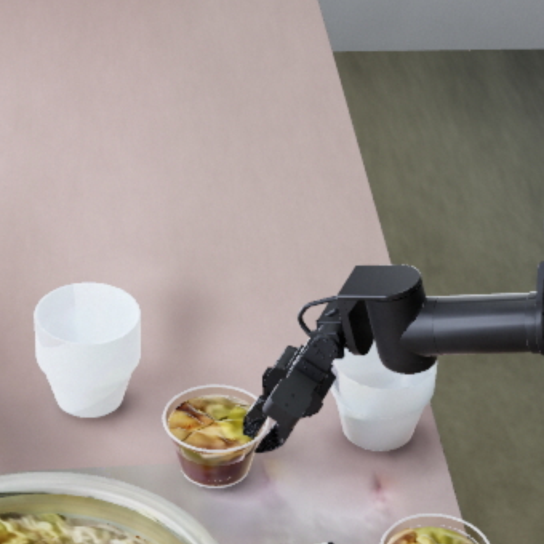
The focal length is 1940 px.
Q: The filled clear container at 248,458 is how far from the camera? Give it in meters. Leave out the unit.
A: 2.66
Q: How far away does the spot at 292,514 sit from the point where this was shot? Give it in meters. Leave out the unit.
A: 2.64
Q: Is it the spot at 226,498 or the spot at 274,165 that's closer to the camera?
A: spot at 226,498
